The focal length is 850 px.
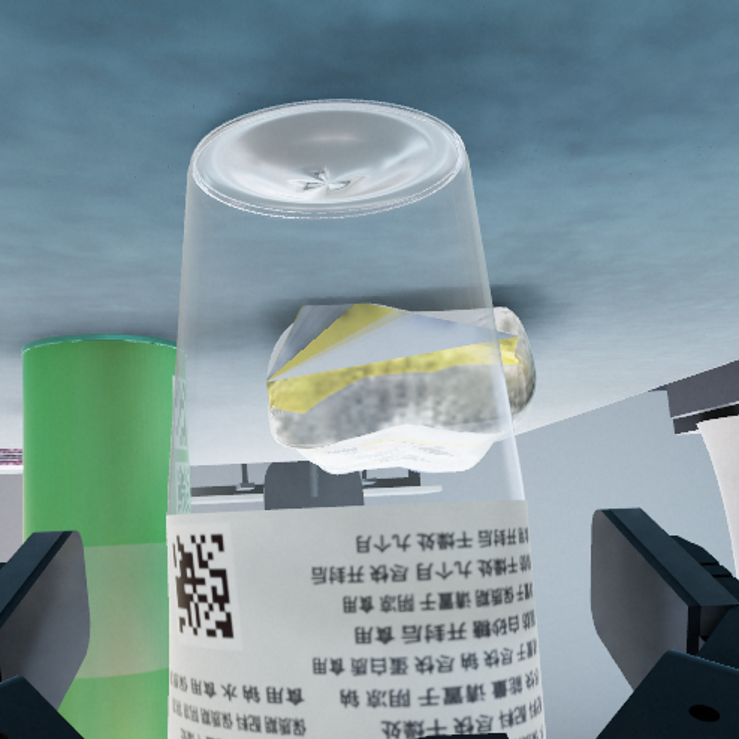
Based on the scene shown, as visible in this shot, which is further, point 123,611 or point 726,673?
point 123,611

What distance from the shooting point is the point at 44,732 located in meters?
0.073

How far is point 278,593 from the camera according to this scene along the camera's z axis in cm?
12.7

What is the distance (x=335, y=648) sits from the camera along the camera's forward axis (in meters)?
0.124

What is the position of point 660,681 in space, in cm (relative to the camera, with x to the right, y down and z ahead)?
(2.7, 2.9, 8.0)

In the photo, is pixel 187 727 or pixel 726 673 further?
pixel 187 727

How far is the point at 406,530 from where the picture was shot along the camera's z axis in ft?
0.412

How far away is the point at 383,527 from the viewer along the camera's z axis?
0.125m

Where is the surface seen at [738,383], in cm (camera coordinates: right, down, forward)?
(29.7, 1.1, 69.9)

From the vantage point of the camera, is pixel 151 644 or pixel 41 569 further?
pixel 151 644

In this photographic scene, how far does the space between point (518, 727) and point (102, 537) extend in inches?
8.39

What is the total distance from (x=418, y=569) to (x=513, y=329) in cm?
19.1

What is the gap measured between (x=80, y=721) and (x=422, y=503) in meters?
0.224

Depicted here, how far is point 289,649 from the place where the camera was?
0.413 feet

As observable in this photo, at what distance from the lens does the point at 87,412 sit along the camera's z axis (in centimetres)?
31.1

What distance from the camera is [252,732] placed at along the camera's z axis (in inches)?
5.04

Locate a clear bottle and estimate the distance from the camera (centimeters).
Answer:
(329, 278), 13.4 centimeters
